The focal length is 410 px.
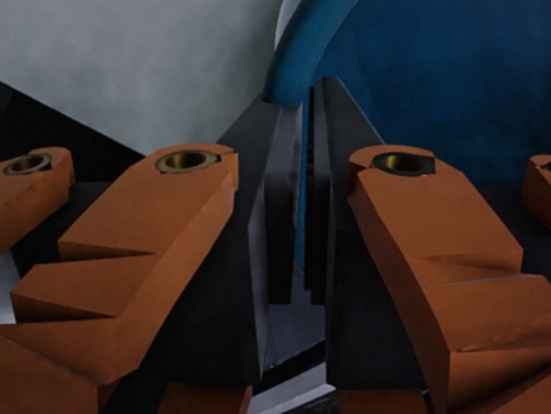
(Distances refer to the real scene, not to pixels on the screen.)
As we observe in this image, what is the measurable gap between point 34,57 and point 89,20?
3.2 centimetres

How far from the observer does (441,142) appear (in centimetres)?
24.1

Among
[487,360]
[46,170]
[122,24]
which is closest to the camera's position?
[487,360]

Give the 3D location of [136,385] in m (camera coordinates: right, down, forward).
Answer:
(-0.141, 0.176, 0.371)

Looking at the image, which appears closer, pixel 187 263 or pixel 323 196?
pixel 187 263

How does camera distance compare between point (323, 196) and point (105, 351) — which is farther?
point (323, 196)

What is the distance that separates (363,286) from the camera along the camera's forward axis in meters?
0.04

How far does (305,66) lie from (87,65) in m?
0.14

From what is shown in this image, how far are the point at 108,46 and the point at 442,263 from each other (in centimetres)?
18.2

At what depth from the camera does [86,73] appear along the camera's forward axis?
0.17m

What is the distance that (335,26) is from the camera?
0.07m

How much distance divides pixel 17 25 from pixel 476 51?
0.22m

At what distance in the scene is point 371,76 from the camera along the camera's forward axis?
193 millimetres

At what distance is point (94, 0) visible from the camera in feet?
0.48

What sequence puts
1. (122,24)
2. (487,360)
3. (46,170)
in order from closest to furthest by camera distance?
(487,360) < (46,170) < (122,24)

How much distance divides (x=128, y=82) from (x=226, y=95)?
0.162 feet

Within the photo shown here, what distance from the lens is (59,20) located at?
0.490 feet

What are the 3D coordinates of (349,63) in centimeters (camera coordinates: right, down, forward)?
(3.3, -6.6, 18.2)

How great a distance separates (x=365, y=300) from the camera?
3.9 centimetres

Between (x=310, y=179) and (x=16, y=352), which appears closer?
(x=16, y=352)

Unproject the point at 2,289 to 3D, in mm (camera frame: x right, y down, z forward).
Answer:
(-1096, 323, 1393)

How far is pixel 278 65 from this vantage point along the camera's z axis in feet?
0.23

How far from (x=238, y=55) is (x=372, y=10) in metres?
0.07
